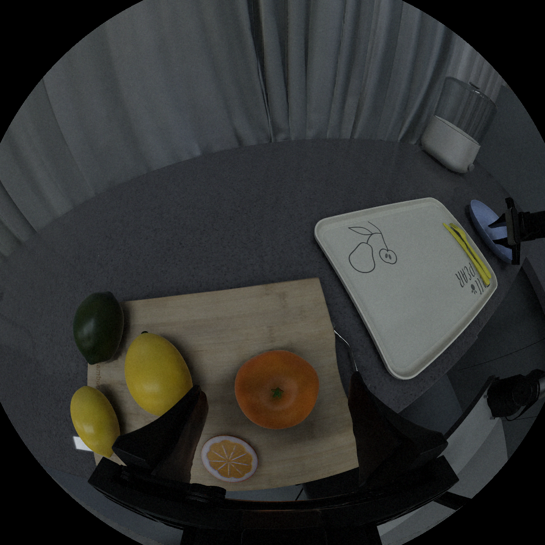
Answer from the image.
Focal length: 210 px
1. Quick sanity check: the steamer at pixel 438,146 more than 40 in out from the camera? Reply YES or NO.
NO
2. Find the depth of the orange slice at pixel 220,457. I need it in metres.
Relative to the camera, the orange slice at pixel 220,457 sits at a depth of 0.142 m.
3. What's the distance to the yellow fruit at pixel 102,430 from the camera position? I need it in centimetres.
From where the picture was taken, the yellow fruit at pixel 102,430 is about 11.1 cm away.
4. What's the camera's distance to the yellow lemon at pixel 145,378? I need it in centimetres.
The estimated depth of the yellow lemon at pixel 145,378 from the camera is 13.0 cm.
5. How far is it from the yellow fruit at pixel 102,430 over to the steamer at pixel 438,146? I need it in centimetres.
In the real scene, the yellow fruit at pixel 102,430 and the steamer at pixel 438,146 are separated by 103.3 cm, point to point.
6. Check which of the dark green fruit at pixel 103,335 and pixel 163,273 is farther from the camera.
Between the dark green fruit at pixel 103,335 and pixel 163,273, the one lying at greater depth is pixel 163,273.
